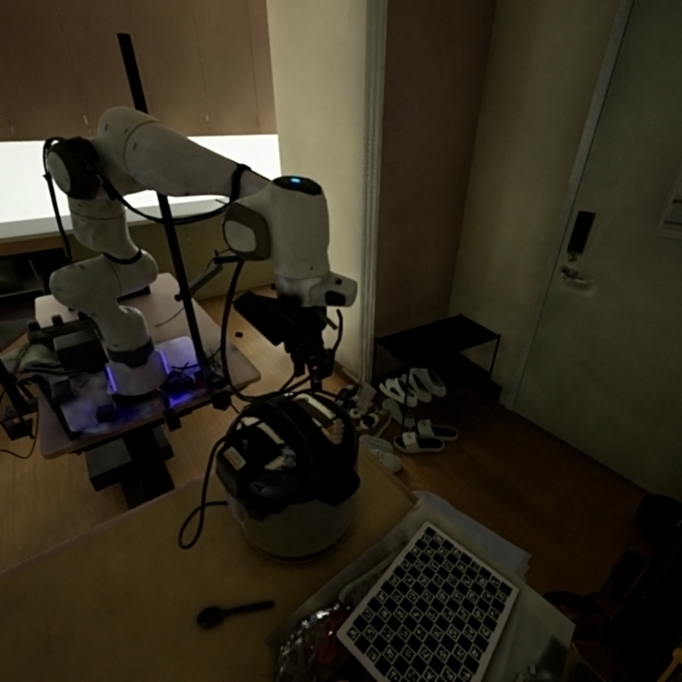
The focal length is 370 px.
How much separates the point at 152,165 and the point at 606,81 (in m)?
1.739

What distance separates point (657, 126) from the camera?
1.369m

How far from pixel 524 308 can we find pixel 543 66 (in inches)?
43.52

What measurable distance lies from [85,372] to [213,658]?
34.06 inches

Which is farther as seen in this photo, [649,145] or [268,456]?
[649,145]

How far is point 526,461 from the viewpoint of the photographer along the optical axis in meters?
1.957

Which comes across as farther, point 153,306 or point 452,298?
point 452,298

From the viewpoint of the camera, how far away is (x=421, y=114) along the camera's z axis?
1706 mm

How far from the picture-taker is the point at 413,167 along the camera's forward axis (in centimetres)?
180.8

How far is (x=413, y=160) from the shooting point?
5.870 feet

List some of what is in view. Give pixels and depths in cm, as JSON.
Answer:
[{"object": "pressure cooker", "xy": [300, 523], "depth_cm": 67.1}, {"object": "dark cable", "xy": [204, 492], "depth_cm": 68.6}, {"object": "shoe rack", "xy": [448, 364], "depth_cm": 233.6}]

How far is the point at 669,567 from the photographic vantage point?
92.1cm

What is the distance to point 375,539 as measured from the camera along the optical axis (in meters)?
0.797

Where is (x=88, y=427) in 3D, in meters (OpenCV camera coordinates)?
(-0.682, 0.233, 1.007)

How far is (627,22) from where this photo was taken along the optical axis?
1.353 m

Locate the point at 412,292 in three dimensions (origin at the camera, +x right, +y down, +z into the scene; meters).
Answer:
(0.421, -0.284, 2.190)

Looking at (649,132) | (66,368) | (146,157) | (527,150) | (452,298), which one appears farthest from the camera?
(452,298)

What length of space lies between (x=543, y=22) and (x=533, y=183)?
0.628 meters
